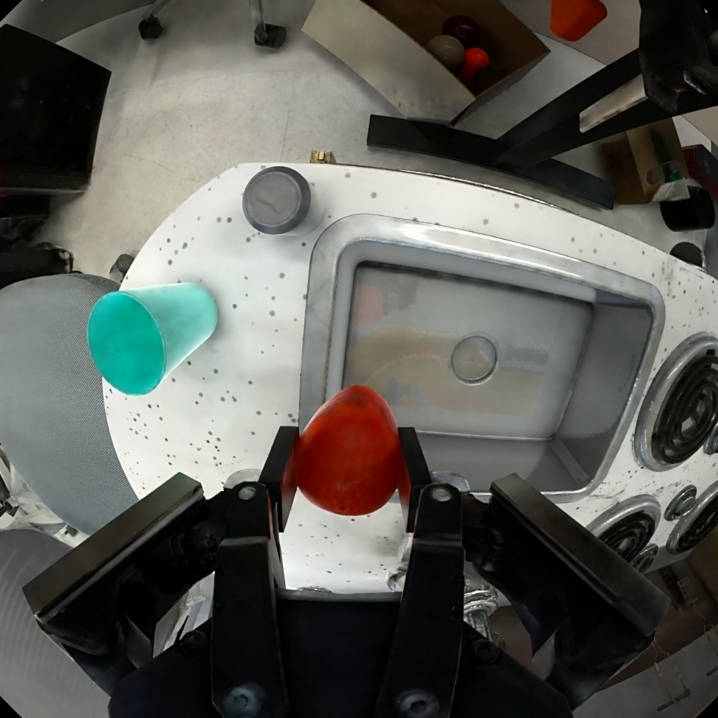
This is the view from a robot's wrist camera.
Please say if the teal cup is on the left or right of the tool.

Left.

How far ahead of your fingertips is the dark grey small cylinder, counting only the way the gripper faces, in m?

About 0.016 metres.

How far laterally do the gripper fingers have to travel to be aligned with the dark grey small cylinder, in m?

Left by 0.028 metres.

